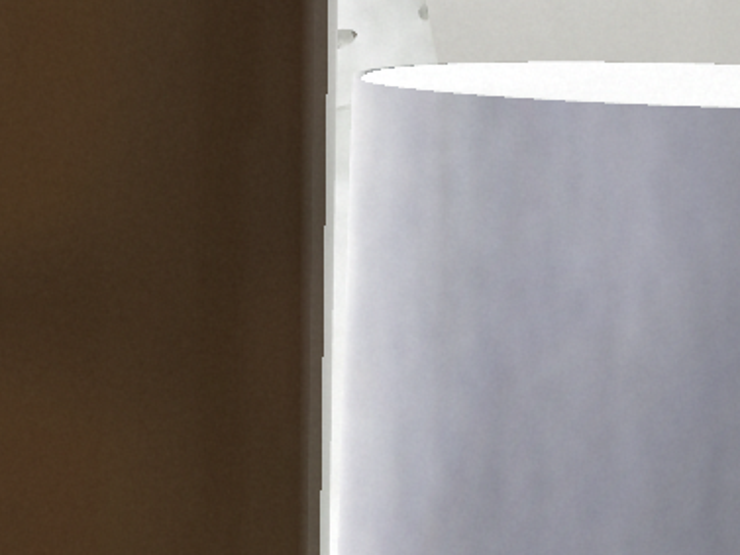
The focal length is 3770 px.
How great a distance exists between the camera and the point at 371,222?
41.3cm

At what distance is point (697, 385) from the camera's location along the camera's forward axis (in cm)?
38.7

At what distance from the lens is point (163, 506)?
20.5 cm

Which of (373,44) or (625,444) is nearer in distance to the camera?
(625,444)

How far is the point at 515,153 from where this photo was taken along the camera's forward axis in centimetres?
39.3

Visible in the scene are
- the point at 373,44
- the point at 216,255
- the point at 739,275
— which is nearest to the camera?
the point at 216,255

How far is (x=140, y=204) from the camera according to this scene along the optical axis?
0.204 m

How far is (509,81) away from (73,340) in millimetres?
219

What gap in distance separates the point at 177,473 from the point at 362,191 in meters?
0.212

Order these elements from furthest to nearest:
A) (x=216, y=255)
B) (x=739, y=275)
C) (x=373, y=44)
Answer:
(x=373, y=44) → (x=739, y=275) → (x=216, y=255)

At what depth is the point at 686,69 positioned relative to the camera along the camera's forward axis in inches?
17.80

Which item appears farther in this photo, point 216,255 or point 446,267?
point 446,267

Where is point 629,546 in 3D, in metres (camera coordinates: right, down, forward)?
(0.027, 0.028, 0.390)

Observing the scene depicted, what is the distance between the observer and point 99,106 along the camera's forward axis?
0.203 metres

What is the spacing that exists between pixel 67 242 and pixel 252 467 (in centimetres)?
1.6

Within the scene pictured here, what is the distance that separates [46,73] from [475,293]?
19.7 cm

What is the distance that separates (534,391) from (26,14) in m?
0.195

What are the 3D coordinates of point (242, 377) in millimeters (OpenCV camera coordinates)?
(-7, 5, 205)

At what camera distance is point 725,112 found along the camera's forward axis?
15.14 inches

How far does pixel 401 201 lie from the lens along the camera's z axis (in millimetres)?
406

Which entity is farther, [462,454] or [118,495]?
[462,454]

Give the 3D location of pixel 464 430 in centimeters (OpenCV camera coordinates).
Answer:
(1.0, 1.6, 39.9)

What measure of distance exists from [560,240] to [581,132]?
0.011 metres
